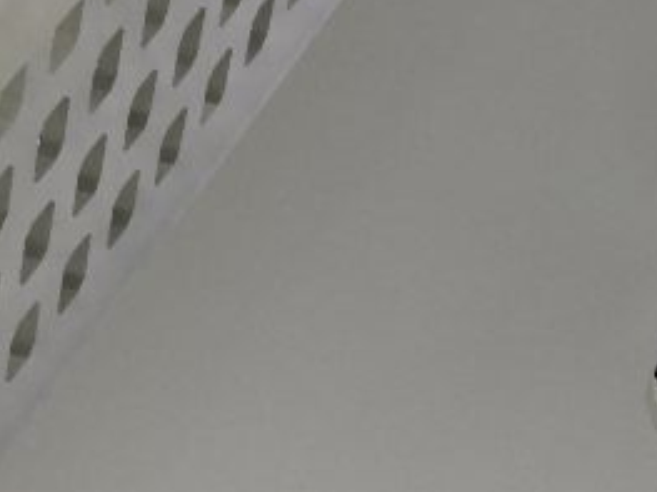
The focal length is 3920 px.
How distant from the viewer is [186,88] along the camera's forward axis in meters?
0.366

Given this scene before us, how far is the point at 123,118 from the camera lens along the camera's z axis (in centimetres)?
35.0

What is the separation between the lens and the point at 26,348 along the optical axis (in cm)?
35.4

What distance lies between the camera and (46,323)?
1.162ft

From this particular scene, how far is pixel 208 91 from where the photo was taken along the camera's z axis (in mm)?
381

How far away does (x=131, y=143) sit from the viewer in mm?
356

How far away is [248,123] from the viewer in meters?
0.396

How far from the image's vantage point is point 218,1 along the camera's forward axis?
36.4 centimetres
